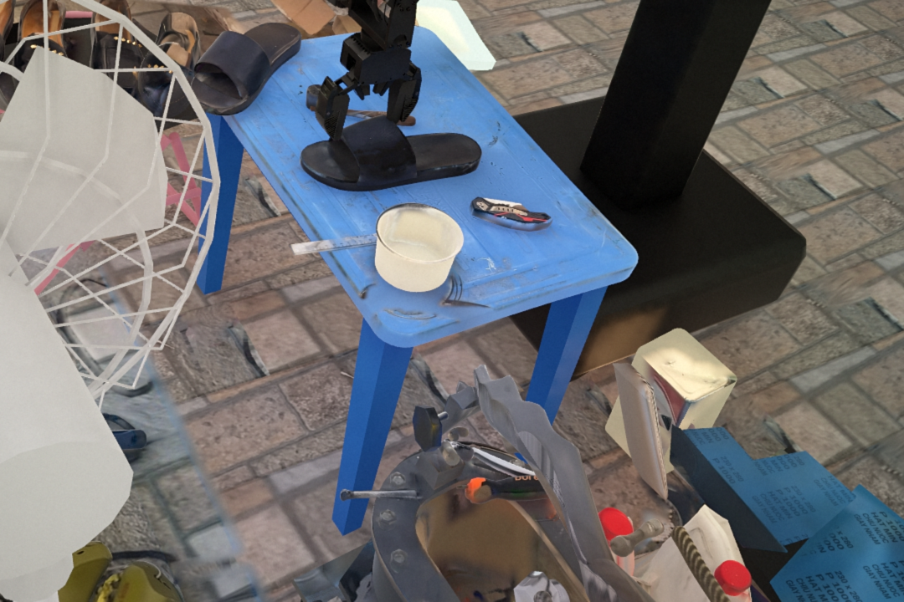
- the black slide sandal at (344, 165) aperture needed: 0.11 meters.
- distance camera to the black slide sandal at (344, 165): 1.47 meters.
